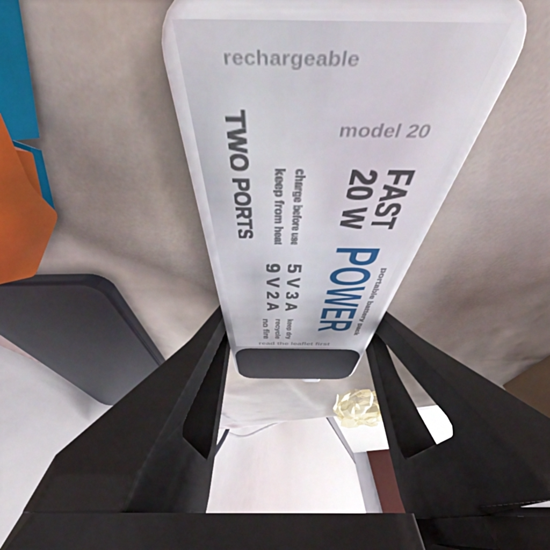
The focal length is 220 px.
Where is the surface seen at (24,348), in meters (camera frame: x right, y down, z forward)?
(-0.161, 0.047, 0.141)

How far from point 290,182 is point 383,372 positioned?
91mm

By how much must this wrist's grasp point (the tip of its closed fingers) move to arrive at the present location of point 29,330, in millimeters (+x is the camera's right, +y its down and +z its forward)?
(-154, 15, 12)

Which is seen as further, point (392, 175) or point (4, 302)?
point (4, 302)

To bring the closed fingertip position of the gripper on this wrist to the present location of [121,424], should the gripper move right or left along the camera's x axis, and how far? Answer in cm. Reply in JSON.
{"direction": "left", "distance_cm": 4.7}

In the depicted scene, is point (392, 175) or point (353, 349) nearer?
point (392, 175)

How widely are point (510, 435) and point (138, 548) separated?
0.075 m

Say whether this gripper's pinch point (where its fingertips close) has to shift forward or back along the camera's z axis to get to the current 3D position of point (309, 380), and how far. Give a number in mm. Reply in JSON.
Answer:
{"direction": "forward", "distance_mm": 38}

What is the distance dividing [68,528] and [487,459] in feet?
0.277

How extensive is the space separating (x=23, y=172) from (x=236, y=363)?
10.9 centimetres

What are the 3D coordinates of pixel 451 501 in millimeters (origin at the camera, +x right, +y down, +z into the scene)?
(49, 63, 62)

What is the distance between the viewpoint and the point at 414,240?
67 mm

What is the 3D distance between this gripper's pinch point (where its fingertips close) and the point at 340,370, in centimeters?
4.3

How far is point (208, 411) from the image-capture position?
0.300 feet

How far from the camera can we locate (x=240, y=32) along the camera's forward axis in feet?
0.128

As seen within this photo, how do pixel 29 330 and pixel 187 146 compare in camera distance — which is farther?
pixel 29 330

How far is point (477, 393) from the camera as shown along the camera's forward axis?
0.191 feet

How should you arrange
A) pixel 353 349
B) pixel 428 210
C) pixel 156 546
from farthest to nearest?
pixel 353 349
pixel 428 210
pixel 156 546

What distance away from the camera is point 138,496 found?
42 mm

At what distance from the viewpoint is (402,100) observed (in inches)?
1.77

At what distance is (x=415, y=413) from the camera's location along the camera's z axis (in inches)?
3.59

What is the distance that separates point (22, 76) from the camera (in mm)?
59

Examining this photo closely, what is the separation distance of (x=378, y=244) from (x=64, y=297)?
14.6cm

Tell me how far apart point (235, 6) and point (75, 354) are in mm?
195

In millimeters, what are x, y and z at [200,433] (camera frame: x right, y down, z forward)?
(-30, 63, 88)

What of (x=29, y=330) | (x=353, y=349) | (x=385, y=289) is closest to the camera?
(x=385, y=289)

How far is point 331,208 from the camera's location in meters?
0.060
